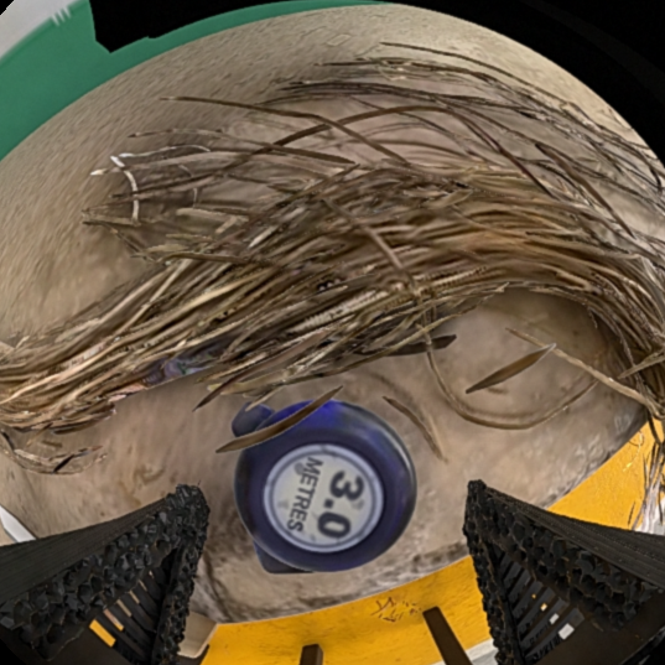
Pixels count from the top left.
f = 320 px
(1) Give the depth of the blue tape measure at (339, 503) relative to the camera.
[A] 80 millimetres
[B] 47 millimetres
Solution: [A]
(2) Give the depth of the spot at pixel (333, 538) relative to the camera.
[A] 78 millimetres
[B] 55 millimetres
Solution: [A]
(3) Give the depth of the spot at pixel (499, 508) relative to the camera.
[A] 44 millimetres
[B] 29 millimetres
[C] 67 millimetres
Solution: [C]
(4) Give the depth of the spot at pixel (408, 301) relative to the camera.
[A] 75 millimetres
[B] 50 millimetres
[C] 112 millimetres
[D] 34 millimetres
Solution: [C]
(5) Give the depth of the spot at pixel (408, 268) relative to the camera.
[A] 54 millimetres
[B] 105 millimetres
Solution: [B]
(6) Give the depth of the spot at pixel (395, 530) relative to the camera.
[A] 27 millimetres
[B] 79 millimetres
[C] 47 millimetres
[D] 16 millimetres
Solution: [B]
